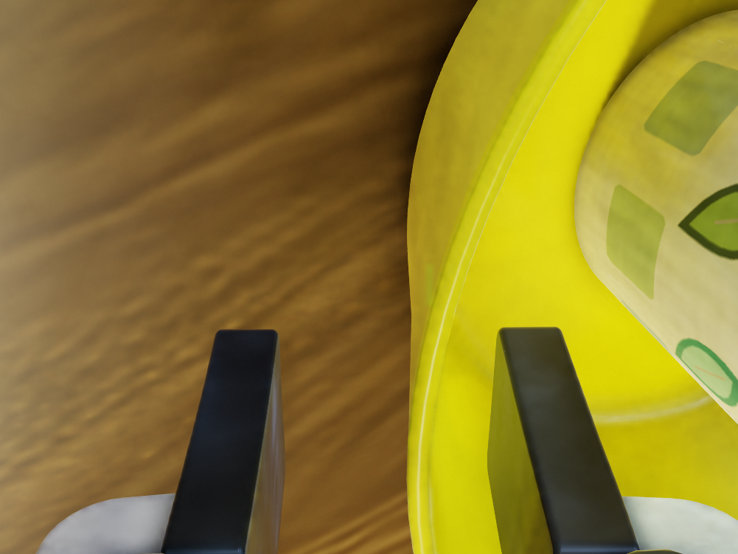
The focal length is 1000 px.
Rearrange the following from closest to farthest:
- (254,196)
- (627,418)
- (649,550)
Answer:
(649,550)
(254,196)
(627,418)

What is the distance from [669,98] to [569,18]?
77mm

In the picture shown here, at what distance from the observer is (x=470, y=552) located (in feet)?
0.48

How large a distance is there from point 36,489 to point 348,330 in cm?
6.1

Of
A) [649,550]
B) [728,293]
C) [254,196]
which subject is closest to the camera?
[649,550]

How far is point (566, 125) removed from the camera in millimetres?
175

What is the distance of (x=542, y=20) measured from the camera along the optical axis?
0.10 meters

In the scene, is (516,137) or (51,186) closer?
(516,137)

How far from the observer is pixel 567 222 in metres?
0.19

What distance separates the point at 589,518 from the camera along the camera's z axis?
0.09 metres

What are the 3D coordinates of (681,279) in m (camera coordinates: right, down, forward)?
(0.048, 0.000, 0.153)

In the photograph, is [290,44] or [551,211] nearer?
[290,44]

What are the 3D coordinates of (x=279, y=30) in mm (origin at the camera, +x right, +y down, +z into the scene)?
(-14, -38, 153)

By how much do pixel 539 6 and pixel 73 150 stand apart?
75 millimetres

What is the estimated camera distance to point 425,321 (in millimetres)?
107

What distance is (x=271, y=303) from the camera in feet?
0.57

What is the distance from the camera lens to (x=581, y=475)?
9.2cm

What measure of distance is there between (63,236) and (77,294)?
0.035ft

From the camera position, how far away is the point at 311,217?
0.17m

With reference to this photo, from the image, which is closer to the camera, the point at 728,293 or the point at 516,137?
the point at 516,137

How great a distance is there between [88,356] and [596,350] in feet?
0.33

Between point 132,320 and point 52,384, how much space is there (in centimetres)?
1.7

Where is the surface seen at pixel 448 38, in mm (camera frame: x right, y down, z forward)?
(13, -39, 165)
